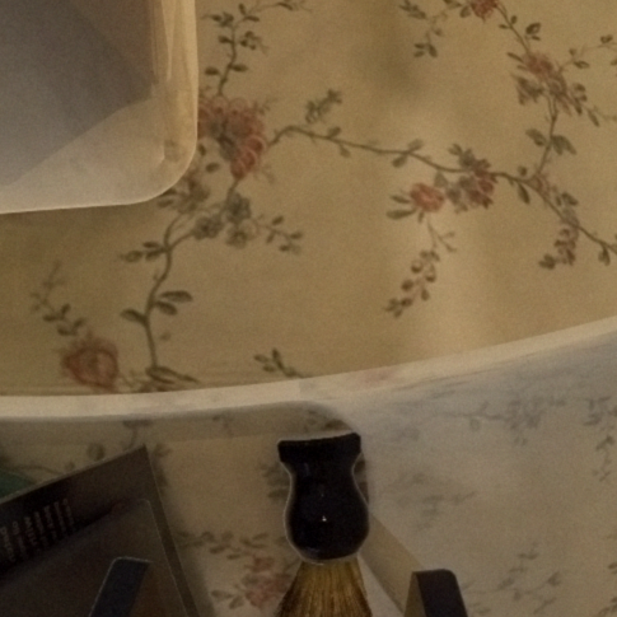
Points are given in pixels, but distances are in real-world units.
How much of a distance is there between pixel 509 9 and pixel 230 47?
15.6cm

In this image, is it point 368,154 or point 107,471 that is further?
point 368,154

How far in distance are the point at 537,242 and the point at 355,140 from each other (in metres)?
0.102

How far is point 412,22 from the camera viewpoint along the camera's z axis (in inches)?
8.78

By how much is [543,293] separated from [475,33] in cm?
14.1

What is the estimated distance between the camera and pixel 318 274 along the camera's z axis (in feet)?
0.728

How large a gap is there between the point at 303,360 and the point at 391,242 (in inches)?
2.64

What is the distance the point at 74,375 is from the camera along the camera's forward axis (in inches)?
8.20

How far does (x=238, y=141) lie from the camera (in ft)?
0.725

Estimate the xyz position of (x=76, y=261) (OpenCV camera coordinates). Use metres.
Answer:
(-0.106, -0.019, 0.209)

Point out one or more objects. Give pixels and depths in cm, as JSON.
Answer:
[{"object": "shaving brush", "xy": [330, 459], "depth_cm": 19.3}]

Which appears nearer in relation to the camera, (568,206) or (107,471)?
(107,471)

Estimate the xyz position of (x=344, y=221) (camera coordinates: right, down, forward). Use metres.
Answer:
(0.016, -0.039, 0.222)

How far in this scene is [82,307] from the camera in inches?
8.18

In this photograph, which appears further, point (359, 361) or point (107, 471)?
point (359, 361)

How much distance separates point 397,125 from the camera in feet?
0.731

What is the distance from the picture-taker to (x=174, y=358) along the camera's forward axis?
216mm

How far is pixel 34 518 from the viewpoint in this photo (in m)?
0.131
